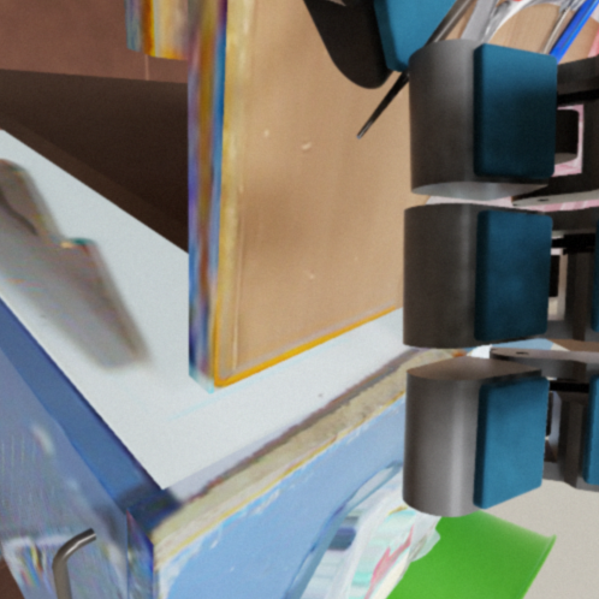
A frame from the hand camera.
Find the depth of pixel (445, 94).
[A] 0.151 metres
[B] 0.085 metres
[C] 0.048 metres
[B] 0.085 metres
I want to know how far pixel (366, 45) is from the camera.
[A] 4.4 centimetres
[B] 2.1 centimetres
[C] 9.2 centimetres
[C] 9.2 centimetres
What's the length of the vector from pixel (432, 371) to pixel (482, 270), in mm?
21 millimetres.
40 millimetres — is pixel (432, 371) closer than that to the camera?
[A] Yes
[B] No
[B] No
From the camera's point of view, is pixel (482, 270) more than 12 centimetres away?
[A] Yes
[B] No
[B] No
